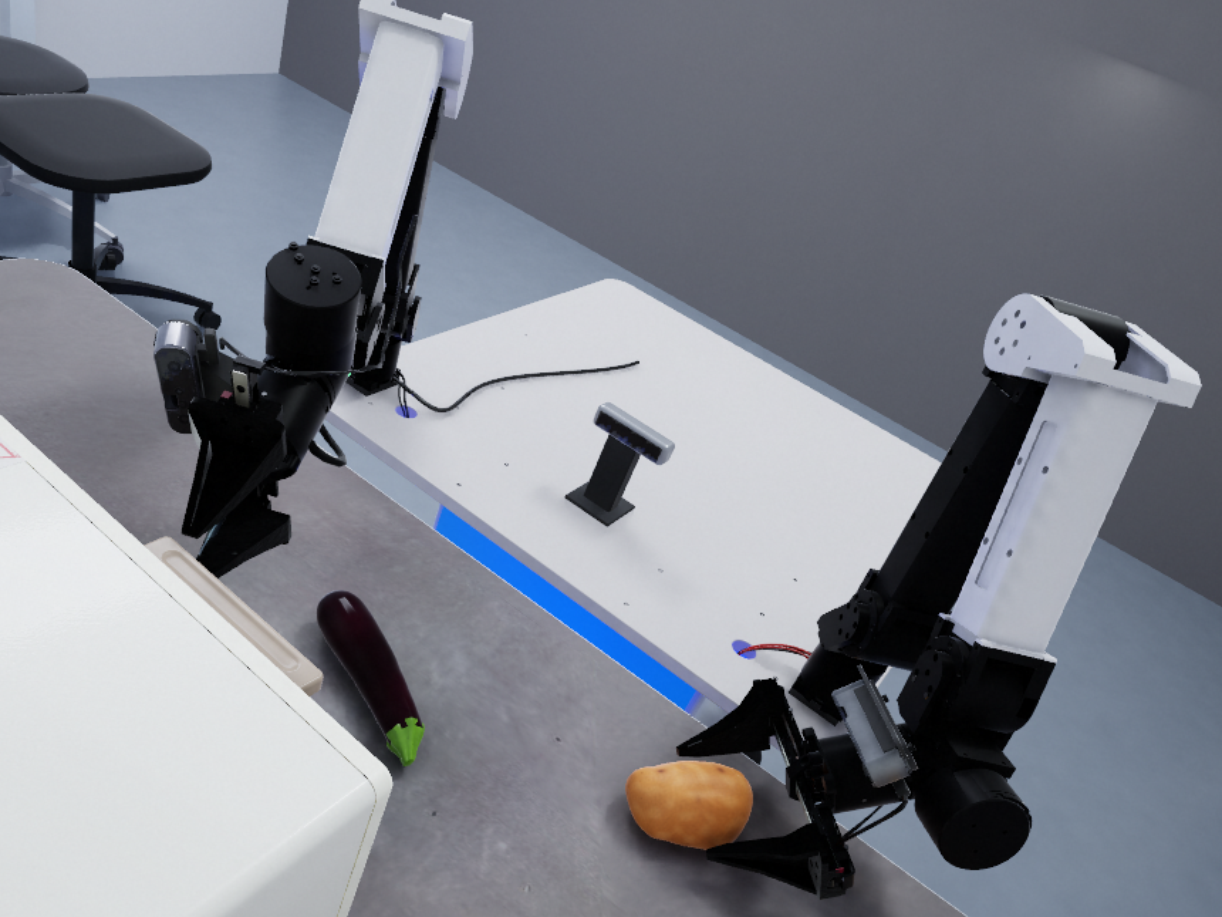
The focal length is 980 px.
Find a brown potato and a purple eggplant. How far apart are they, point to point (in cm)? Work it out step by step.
Brown potato: pixel (669, 809), depth ≈ 72.9 cm
Purple eggplant: pixel (365, 666), depth ≈ 76.4 cm
Gap in the image plane ≈ 25.3 cm
Depth gap = 76.4 - 72.9 = 3.5 cm
Straight-line distance = sqrt(gap in the image plane^2 + depth gap^2) = sqrt(25.3^2 + 3.5^2) = 25.5 cm
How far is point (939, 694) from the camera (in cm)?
70.2
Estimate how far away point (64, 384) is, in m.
0.987
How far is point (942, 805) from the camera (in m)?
0.675
